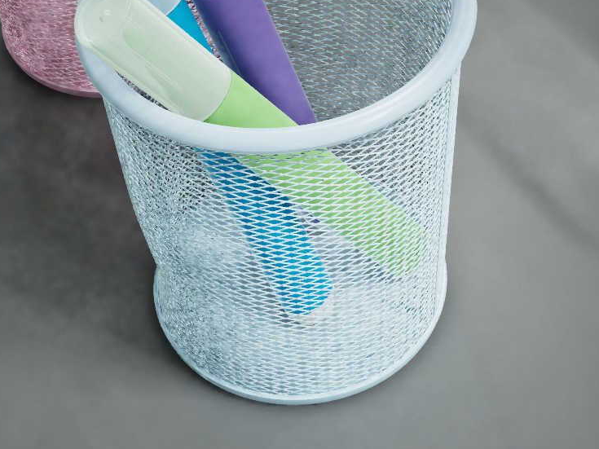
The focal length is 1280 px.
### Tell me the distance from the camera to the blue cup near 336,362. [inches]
12.7 inches

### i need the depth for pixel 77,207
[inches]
15.1 inches

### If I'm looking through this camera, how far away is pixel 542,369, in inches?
13.2 inches

